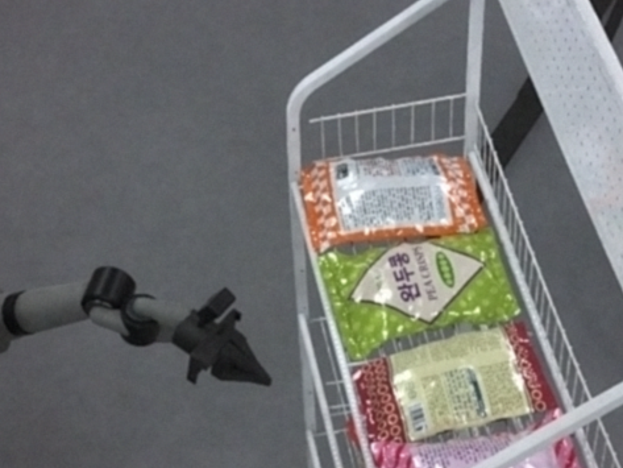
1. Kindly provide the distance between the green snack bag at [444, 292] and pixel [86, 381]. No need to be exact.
1.3 m
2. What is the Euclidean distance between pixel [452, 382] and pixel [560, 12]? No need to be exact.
0.5 m
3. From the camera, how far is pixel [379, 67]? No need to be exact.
3.9 m
